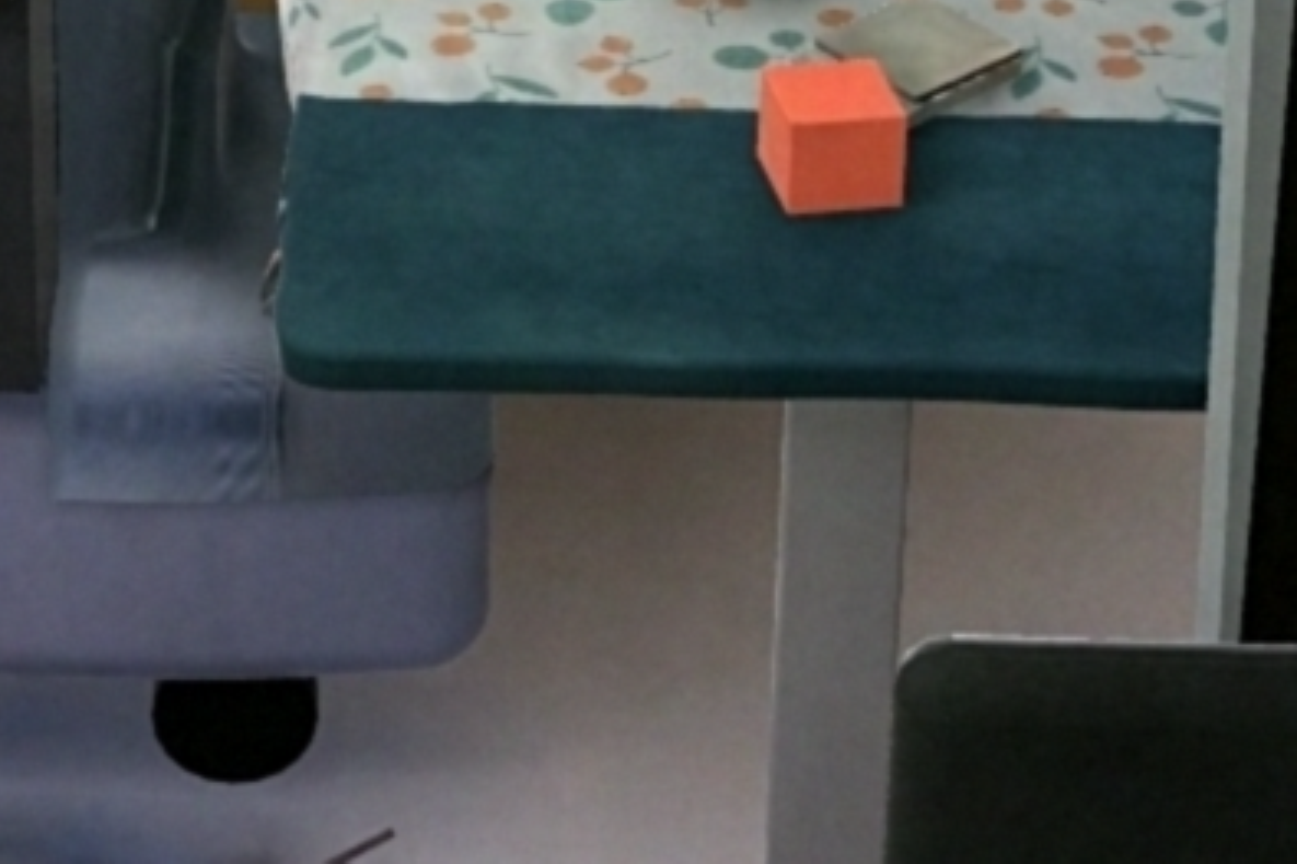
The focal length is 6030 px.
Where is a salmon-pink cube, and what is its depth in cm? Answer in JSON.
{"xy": [809, 133], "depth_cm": 375.0}
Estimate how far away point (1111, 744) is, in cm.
287.7
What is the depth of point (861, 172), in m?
3.773
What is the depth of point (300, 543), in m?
4.235
